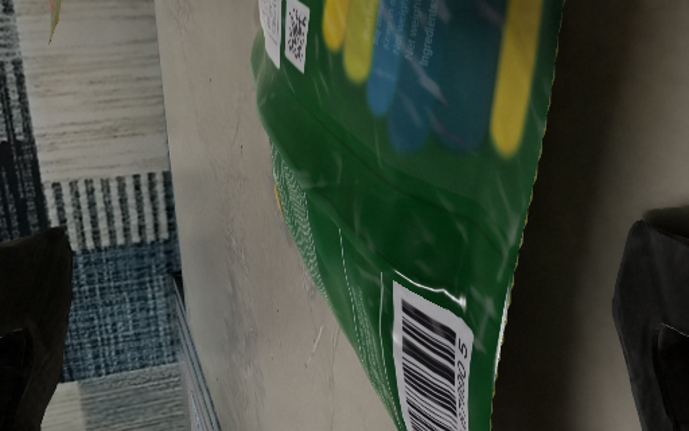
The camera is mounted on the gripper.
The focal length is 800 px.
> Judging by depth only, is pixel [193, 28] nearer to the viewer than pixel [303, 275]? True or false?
False
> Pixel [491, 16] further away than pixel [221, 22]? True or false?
False
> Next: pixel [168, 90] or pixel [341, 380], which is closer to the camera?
Pixel [341, 380]
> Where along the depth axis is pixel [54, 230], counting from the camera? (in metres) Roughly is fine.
About 0.10 m
